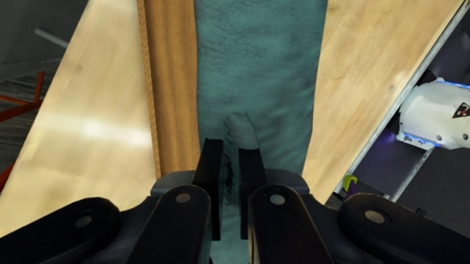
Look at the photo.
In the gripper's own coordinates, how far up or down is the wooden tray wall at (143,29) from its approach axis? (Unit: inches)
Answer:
up 2.4
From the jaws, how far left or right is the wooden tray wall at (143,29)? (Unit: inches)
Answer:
left 4.4
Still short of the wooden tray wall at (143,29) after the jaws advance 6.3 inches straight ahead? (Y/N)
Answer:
Y
